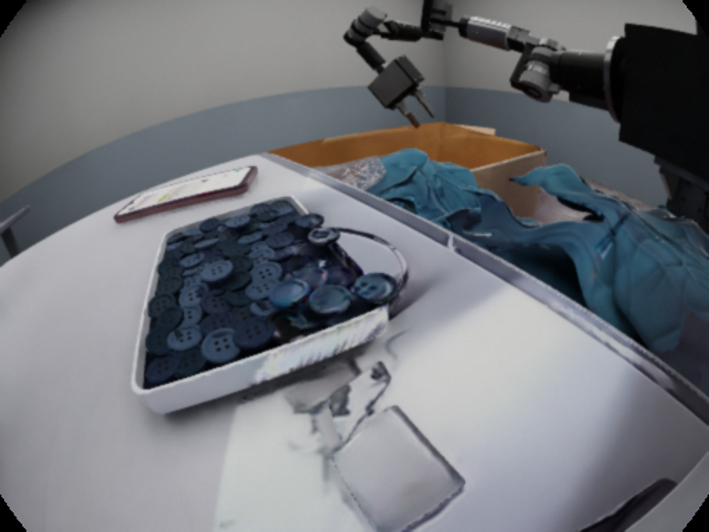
Query: Let me know the depth of the shirt button near [281, 294].
a. 33.8 cm b. 14.4 cm c. 22.1 cm d. 9.4 cm
Result: d.
Query: Is pixel [459, 25] more than 30 cm from where the picture was taken?
a. Yes b. No
Result: a.
Query: Does the camera see the smartphone near [197, 193] at a greater distance than pixel [580, 229]?
a. Yes b. No
Result: a.
